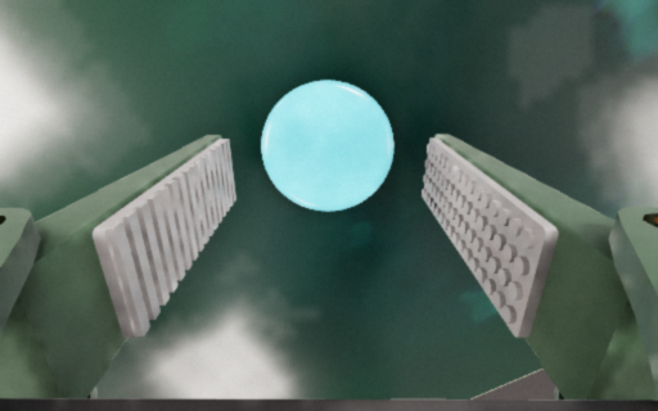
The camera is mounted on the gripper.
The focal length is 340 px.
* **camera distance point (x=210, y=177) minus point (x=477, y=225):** 2.1cm.
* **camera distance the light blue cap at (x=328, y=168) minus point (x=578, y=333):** 8.8cm.
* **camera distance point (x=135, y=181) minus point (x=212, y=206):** -2.7cm.
